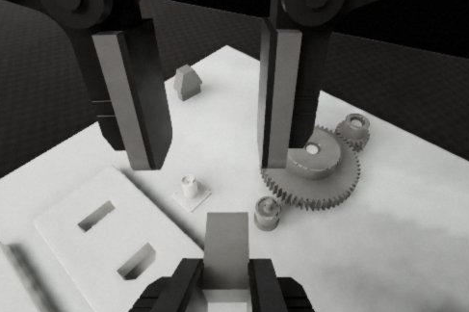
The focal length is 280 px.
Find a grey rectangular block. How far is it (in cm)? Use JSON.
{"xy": [227, 283], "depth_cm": 7.1}
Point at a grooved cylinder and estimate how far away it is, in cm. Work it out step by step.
Position in the image: (268, 221)
Opposite edges: (254, 211), (279, 215)
Apparent size = sqrt((279 - 254)^2 + (215 - 211)^2) = 25 px
Real size: about 1.3 cm
Distance from the camera = focal length * real size / apparent size = 280 * 1.3 / 25 = 14.6 cm
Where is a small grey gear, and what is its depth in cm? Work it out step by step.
Position in the image: (361, 140)
Opposite edges: (344, 119), (367, 142)
Apparent size = sqrt((367 - 344)^2 + (142 - 119)^2) = 33 px
Real size: about 2.2 cm
Distance from the camera = focal length * real size / apparent size = 280 * 2.2 / 33 = 18.7 cm
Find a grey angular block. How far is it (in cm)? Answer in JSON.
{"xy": [184, 83], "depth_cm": 21.2}
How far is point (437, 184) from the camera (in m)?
0.175
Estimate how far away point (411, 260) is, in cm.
14.5
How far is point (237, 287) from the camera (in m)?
0.070
